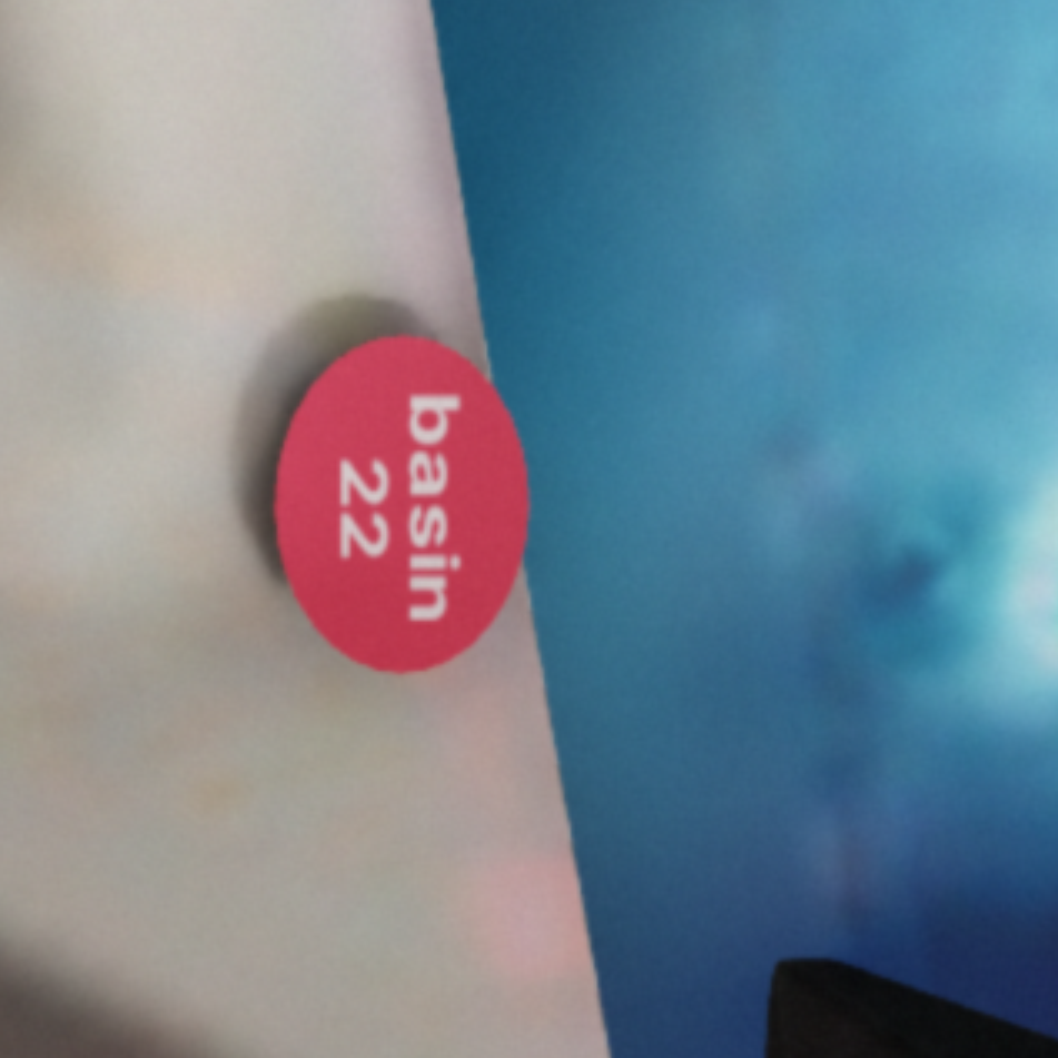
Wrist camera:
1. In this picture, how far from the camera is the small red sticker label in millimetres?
In camera coordinates, the small red sticker label has a depth of 162 mm.
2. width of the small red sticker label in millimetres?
The real width of the small red sticker label is roughly 18 mm.
